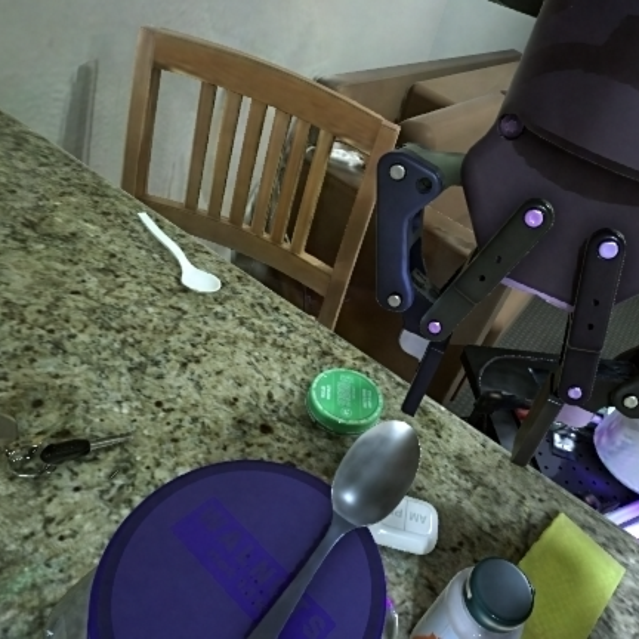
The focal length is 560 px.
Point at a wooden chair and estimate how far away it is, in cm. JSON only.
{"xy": [298, 265], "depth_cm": 111.6}
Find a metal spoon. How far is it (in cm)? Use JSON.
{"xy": [370, 463], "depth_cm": 27.4}
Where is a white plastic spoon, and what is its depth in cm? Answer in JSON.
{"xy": [188, 271], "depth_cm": 60.5}
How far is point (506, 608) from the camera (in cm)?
31.9
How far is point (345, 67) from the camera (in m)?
1.664
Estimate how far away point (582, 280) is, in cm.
18.5
